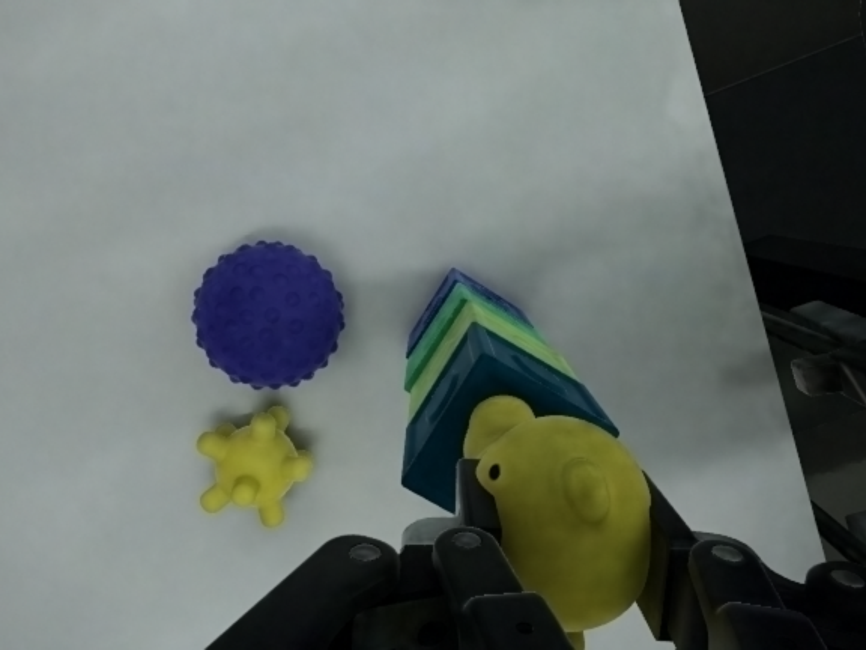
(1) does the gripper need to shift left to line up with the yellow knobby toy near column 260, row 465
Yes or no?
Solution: yes
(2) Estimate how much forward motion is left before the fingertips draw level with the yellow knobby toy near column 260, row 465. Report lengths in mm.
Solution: 218
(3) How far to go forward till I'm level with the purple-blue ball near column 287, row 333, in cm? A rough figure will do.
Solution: 19
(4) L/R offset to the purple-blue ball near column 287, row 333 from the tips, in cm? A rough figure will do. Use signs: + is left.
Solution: 10
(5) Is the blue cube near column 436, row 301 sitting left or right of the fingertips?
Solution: left
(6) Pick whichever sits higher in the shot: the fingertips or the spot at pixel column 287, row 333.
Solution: the spot at pixel column 287, row 333
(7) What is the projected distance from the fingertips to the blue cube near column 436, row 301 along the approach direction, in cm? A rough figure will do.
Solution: 23
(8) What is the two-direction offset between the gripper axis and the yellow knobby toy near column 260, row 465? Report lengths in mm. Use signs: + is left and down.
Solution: [128, 89]
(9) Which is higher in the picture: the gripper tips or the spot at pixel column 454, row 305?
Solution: the spot at pixel column 454, row 305
